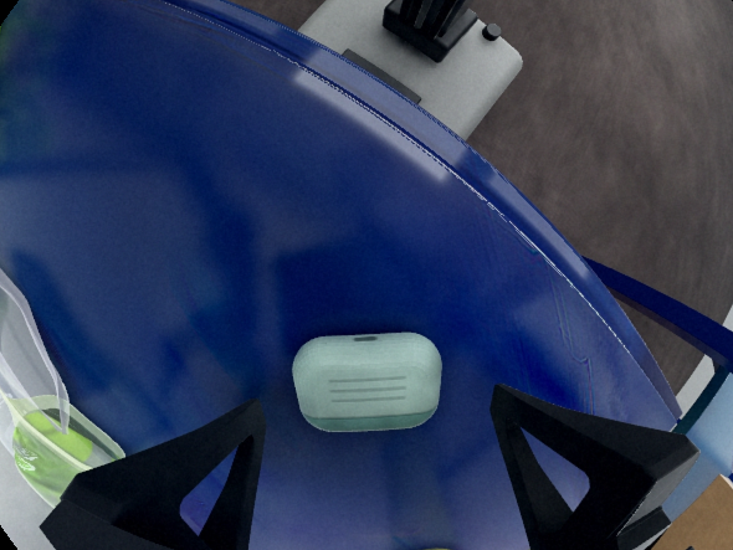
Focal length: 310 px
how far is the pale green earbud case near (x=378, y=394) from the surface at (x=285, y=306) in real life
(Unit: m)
0.051
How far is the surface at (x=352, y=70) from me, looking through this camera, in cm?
9.7
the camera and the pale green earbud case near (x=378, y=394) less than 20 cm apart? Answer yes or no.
Yes.
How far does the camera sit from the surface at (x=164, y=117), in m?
0.098
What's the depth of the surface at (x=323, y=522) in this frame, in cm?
17.7
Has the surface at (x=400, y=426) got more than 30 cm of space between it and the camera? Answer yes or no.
No.
